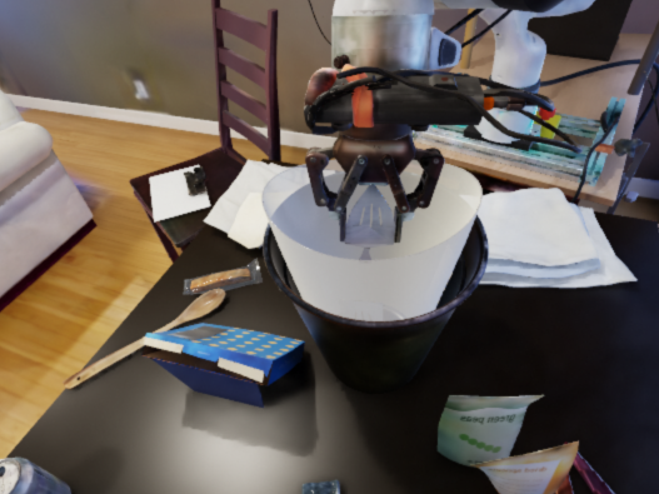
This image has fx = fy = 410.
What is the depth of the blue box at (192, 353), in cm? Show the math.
Actual size ≈ 20.7 cm
Edge pixels: (140, 342), (283, 374)
Size in the image = √((283 - 140)² + (374 - 342)²) = 147 px
Distance = focal length × actual size / size in the image = 410 × 20.7 / 147 = 57.7 cm
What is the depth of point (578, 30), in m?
1.435
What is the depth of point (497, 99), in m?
0.307
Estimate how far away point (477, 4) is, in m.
0.365
